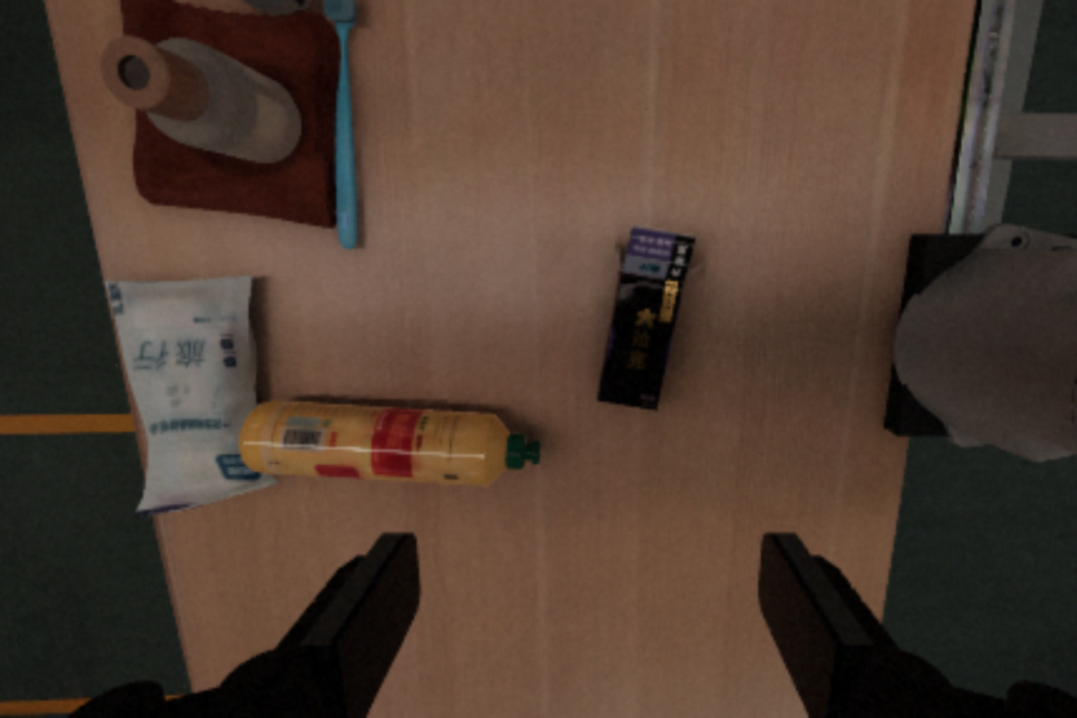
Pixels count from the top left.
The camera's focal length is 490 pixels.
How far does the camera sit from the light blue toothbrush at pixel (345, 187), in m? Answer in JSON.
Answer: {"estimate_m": 0.386}
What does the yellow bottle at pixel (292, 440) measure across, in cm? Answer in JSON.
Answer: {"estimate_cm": 5.7}
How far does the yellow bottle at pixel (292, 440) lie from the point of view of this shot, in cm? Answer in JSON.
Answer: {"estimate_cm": 38.2}
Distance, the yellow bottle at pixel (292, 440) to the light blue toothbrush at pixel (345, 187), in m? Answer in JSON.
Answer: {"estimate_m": 0.202}
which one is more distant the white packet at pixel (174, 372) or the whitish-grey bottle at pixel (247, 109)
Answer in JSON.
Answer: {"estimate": "white packet"}
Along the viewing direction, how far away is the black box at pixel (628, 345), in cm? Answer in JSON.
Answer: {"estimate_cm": 39.5}
